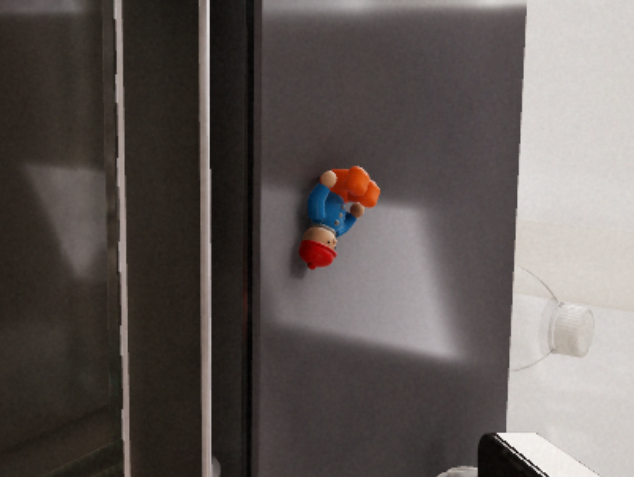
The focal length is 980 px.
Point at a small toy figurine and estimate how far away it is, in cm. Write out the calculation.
Position in the image: (317, 248)
Opposite edges: (299, 254), (364, 169)
Size in the image = sqrt((364 - 299)^2 + (254 - 169)^2) = 107 px
Real size: about 3.2 cm
Distance = focal length * real size / size in the image = 980 * 3.2 / 107 = 29.3 cm
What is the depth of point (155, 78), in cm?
24.3
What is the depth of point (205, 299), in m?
0.248
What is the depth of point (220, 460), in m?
0.293
